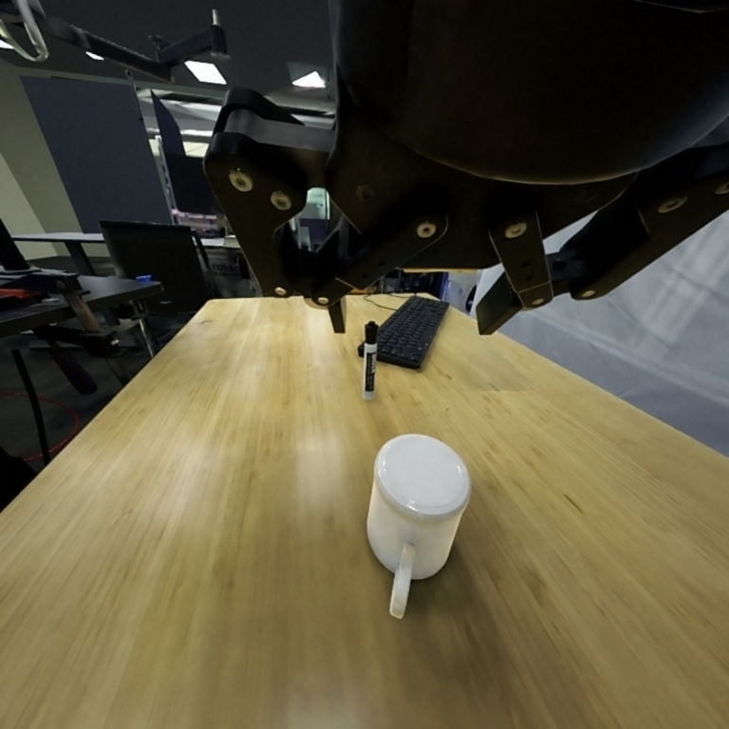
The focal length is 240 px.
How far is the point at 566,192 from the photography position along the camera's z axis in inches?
2.56

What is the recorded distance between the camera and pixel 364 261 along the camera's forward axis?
83mm

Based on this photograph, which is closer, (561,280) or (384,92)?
(384,92)

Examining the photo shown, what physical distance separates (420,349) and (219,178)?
0.44 m

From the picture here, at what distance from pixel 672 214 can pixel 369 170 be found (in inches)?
3.41

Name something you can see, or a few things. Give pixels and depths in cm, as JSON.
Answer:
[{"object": "black keyboard", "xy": [417, 336], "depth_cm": 52.6}, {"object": "white mug", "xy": [427, 500], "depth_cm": 15.0}]

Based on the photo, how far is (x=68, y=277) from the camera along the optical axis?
32.0cm

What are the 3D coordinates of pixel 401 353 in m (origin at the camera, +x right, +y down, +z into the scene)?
(0.071, -0.021, 0.454)

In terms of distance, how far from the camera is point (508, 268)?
84 millimetres

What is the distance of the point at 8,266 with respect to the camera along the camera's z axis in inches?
17.95

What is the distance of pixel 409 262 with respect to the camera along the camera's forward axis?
0.09 m

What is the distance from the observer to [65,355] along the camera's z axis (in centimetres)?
38.6

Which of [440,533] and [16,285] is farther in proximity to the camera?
[16,285]

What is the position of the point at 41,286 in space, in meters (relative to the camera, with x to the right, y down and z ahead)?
(-0.435, -0.105, 0.324)

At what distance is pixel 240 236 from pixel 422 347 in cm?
43.4

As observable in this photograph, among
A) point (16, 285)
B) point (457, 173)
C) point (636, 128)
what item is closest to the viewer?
point (636, 128)

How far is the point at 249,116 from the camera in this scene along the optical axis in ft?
0.20

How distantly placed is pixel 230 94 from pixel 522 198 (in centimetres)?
8.2
